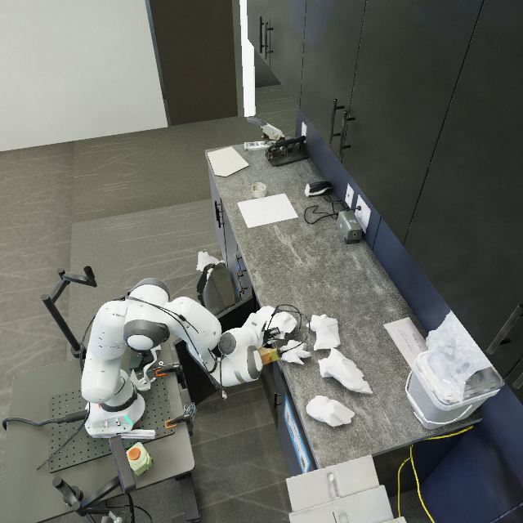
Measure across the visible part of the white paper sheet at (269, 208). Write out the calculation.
True size: about 27.9 cm
Endpoints: (242, 215), (290, 204)
Size in pixels = sqrt((290 - 242)^2 + (215 - 204)^2) = 49 px
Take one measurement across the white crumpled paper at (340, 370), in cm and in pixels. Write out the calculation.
True size: about 21.8 cm
Endpoints: (323, 358), (372, 393)
Size in pixels = sqrt((372 - 323)^2 + (393 - 358)^2) = 60 px
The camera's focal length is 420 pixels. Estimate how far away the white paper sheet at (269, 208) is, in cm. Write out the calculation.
Depth = focal length * true size / size in pixels = 420 * 27.9 / 49 = 239.1 cm
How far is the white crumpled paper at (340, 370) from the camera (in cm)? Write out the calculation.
Depth = focal length * true size / size in pixels = 420 * 21.8 / 60 = 152.6 cm
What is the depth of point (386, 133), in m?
1.150
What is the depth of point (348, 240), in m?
2.113
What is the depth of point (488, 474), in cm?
155.5
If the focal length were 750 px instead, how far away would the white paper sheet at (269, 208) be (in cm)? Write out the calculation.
Depth = focal length * true size / size in pixels = 750 * 27.9 / 49 = 427.0 cm
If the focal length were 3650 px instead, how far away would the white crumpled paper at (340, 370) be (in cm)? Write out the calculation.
Depth = focal length * true size / size in pixels = 3650 * 21.8 / 60 = 1326.2 cm
